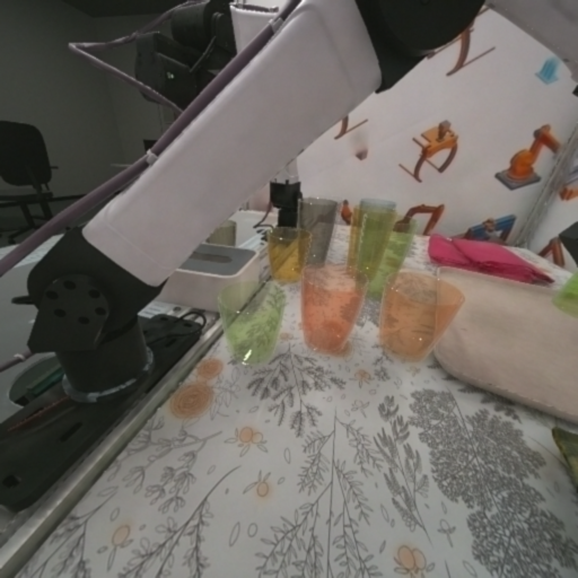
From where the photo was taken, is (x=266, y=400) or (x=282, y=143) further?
(x=266, y=400)

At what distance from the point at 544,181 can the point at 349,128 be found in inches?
25.90

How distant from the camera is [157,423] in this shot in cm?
21.4

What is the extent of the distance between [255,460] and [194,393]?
90 mm

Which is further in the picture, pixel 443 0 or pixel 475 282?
pixel 475 282

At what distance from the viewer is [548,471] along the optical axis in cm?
20.1

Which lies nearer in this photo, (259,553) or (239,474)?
(259,553)

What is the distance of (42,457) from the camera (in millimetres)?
170

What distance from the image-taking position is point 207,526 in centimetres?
15.8

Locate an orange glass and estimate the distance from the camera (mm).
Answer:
[422, 298], 326 mm

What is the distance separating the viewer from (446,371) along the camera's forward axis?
11.51 inches

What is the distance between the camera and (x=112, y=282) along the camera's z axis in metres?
0.163

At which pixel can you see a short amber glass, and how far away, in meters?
(294,257), 0.437 meters

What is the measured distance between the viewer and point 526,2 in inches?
6.12

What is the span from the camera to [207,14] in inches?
12.94

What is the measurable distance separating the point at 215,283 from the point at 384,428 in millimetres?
262

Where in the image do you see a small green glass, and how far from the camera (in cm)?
(261, 324), 24.5 cm

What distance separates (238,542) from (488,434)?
0.230m

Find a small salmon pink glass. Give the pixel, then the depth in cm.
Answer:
[333,294], 24.9 cm

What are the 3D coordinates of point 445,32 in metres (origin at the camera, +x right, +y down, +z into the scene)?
(0.079, -0.129, 0.122)

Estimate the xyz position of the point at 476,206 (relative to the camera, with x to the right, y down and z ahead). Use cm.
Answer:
(67.0, -29.6, 86.5)
